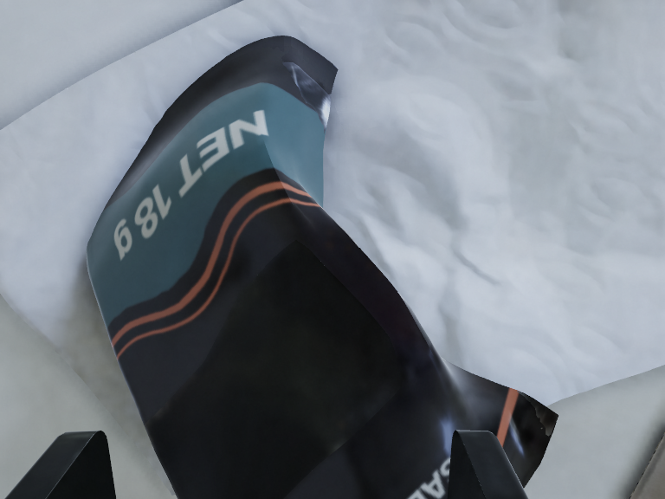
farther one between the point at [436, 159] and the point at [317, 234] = The point at [436, 159]
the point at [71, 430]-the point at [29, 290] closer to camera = The point at [29, 290]
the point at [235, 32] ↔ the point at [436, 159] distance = 8.4 cm
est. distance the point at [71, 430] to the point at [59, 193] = 12.9 cm
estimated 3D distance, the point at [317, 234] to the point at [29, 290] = 12.5 cm
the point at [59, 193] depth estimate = 19.1 cm
